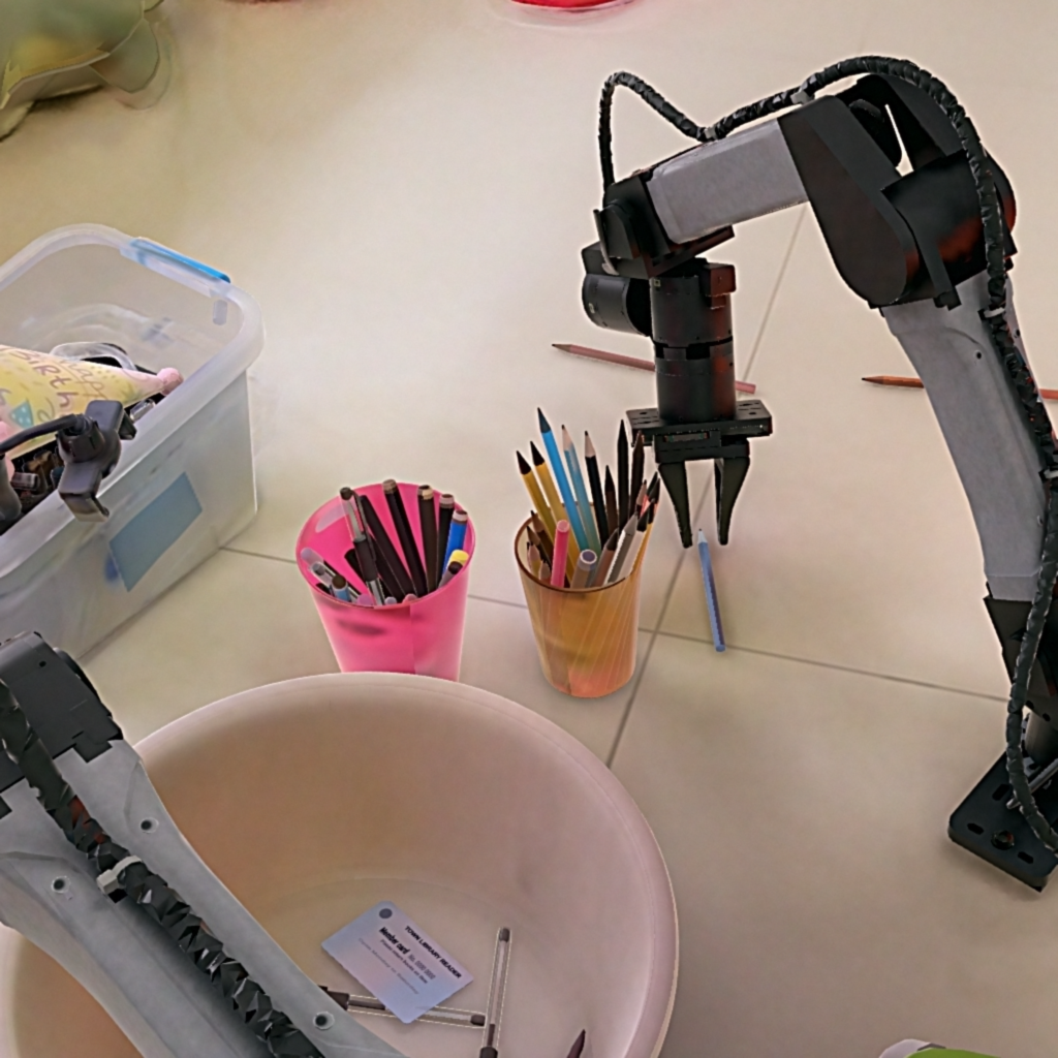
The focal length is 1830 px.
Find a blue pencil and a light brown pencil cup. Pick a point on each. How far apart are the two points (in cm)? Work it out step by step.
Blue pencil: at (712, 608), depth ≈ 130.9 cm
Light brown pencil cup: at (603, 639), depth ≈ 121.3 cm
Gap across the image ≈ 8.3 cm
Depth gap = 130.9 - 121.3 = 9.6 cm
Distance = √(gap across the image² + depth gap²) = √(8.3² + 9.6²) = 12.7 cm
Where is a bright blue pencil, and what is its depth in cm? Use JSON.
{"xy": [564, 480], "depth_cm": 121.2}
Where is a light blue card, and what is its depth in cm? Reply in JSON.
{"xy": [386, 936], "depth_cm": 112.1}
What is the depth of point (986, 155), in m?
1.029
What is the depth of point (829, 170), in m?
1.043
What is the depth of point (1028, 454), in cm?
106.9
